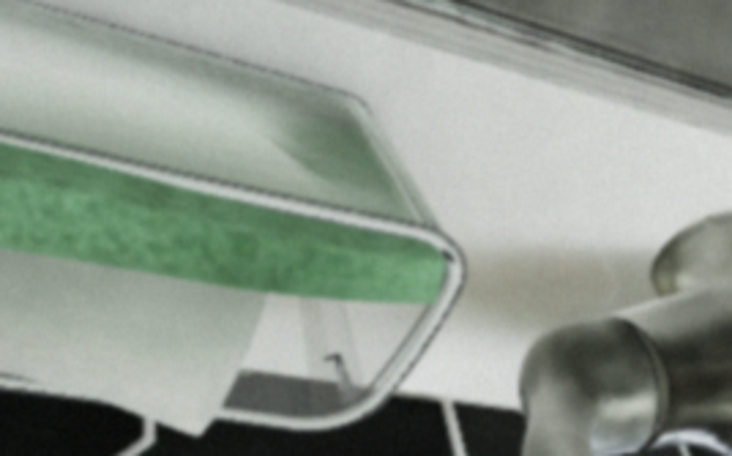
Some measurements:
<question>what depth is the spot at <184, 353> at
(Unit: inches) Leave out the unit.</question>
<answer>10.6</answer>
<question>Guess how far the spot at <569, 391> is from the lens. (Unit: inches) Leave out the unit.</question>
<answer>10.4</answer>
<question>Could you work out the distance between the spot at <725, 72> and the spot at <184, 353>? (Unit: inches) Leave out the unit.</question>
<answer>7.7</answer>
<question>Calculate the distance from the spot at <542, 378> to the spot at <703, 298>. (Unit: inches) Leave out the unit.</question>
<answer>2.6</answer>
